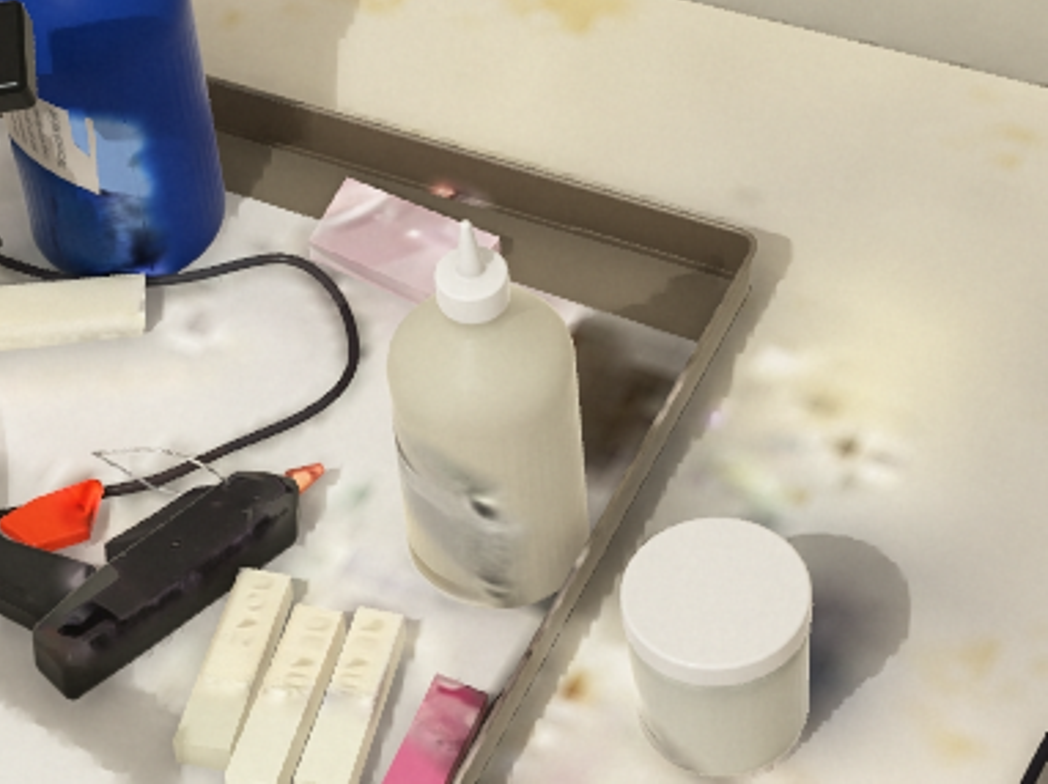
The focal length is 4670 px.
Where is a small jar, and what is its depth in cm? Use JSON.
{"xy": [700, 662], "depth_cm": 187.7}
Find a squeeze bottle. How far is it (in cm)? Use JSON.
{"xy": [473, 453], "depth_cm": 192.2}
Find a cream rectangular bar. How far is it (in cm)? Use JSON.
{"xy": [83, 300], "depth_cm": 211.9}
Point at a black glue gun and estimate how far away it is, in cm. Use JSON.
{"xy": [50, 585], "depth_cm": 200.9}
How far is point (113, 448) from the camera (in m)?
2.08
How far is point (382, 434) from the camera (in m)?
2.08
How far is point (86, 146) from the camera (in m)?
2.08
